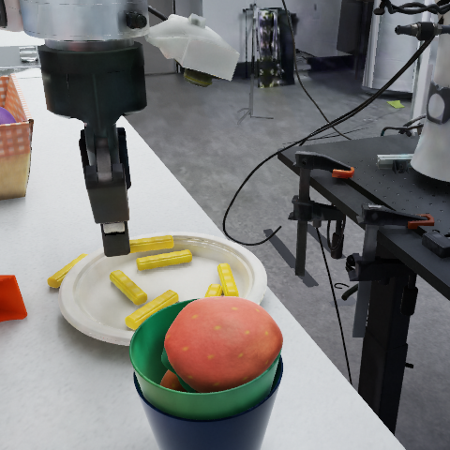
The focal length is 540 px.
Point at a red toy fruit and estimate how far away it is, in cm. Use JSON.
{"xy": [204, 352], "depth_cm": 25.6}
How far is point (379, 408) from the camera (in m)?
1.056
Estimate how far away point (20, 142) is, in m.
0.620
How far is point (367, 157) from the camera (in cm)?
101.3
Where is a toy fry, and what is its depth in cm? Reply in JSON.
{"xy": [154, 244], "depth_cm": 48.3}
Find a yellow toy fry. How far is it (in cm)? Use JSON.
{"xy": [134, 290], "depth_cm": 47.5}
